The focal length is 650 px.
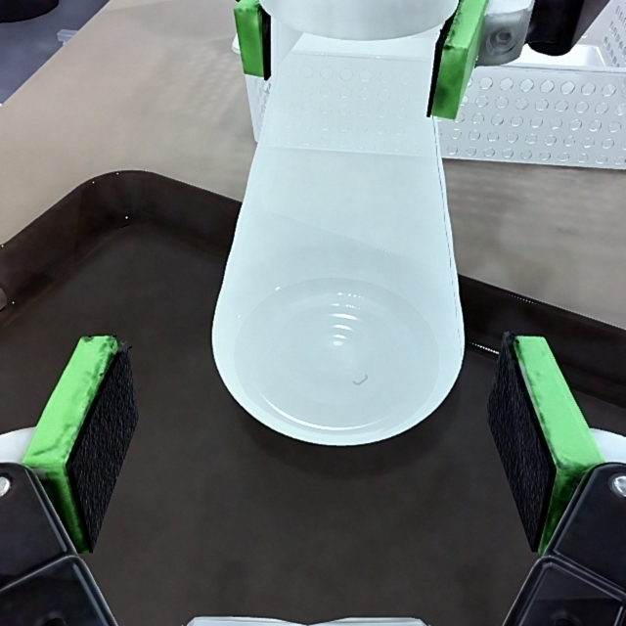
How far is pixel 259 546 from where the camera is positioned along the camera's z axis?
252mm

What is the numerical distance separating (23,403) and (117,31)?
0.41m

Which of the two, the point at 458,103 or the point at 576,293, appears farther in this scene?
the point at 576,293

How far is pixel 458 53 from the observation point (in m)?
0.17

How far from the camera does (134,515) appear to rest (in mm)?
260

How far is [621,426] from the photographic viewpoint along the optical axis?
11.52 inches

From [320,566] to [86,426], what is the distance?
0.528ft

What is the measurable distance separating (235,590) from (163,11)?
54.6 centimetres

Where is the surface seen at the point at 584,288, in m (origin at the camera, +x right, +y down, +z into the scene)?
(0.150, -0.014, 0.360)

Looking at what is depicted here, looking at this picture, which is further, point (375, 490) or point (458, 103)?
point (375, 490)

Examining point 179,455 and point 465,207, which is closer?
point 179,455

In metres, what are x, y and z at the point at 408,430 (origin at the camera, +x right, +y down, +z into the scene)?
(0.042, 0.052, 0.289)

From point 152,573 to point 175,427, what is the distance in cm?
6.4

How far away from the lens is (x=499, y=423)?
0.443ft

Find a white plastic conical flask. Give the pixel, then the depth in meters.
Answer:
(352,287), 0.205 meters

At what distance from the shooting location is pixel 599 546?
3.41 inches

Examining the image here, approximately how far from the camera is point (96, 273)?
360 millimetres

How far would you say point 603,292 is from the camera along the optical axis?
358 mm
